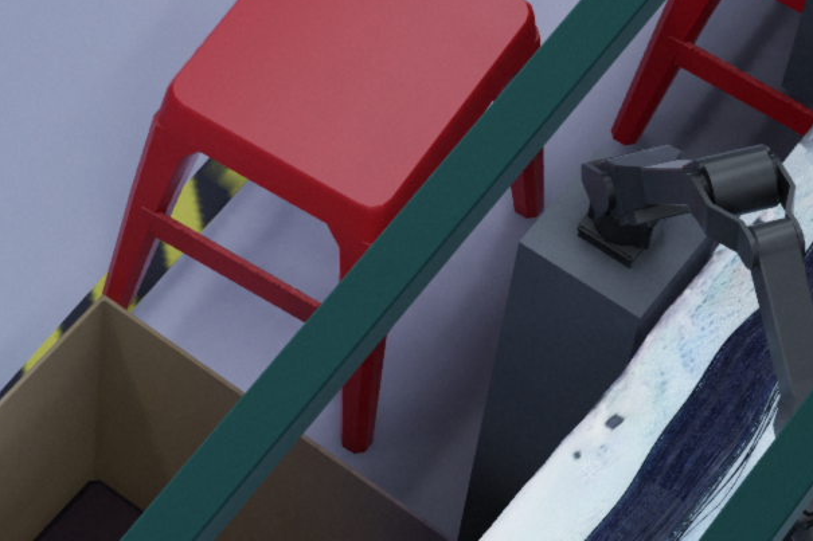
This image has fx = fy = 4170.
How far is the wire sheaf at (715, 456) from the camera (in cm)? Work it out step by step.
Real span ≈ 3.8 cm
Opposite edges: (704, 448), (737, 472)
Span in pixels = sqrt((737 - 704)^2 + (472 - 448)^2) = 41 px
Distance from the camera = focal length * real span / span in pixels = 4170 * 3.8 / 41 = 386.5 cm
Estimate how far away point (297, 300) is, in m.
4.574
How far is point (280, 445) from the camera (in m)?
2.544
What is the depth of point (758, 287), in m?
3.595
